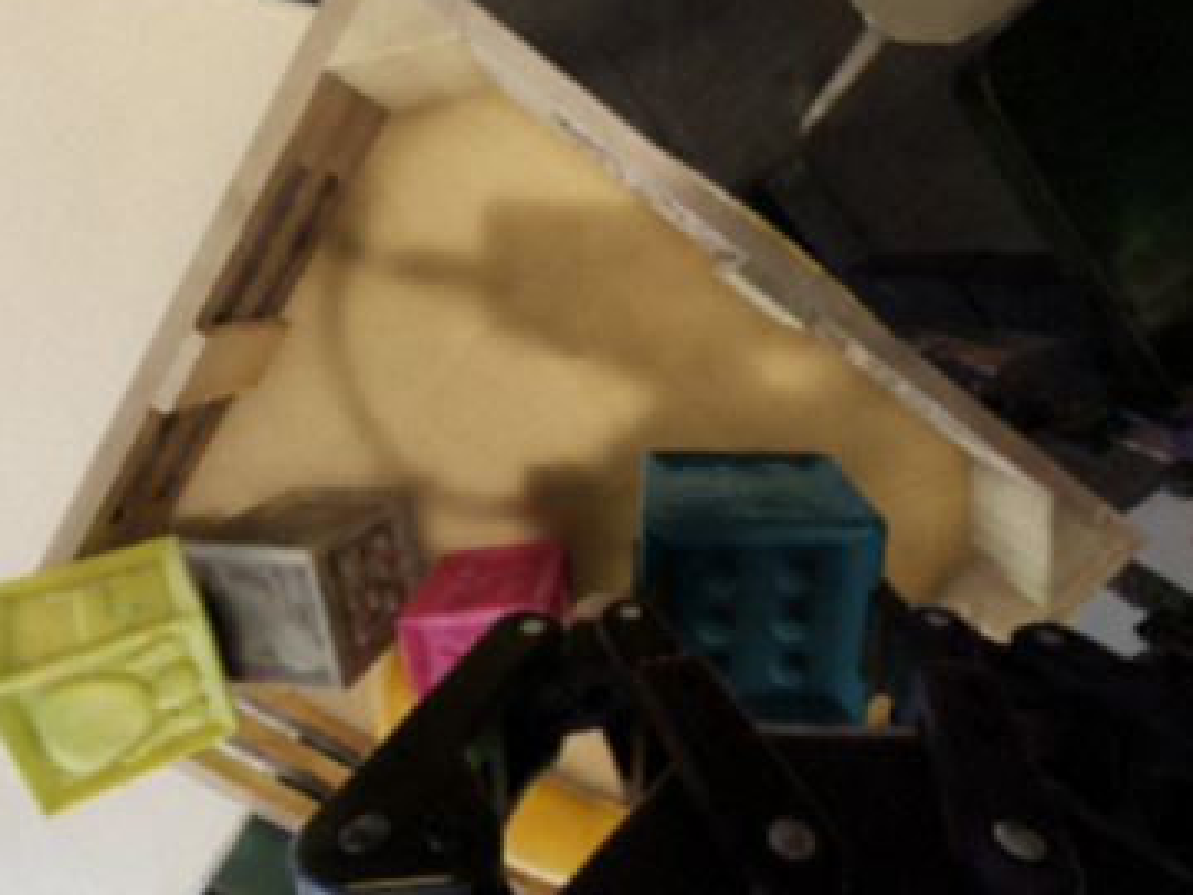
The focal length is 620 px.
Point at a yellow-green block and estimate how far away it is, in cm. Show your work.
Pixel: (111, 674)
Edge pixels: (59, 566), (131, 781)
Apparent size = √((131 - 59)² + (781 - 566)²) = 227 px
Real size ≈ 7.4 cm
Depth = focal length × real size / apparent size = 620 × 7.4 / 227 = 20.2 cm
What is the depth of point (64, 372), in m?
0.249
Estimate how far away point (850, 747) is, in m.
0.090
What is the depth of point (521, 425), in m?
0.248
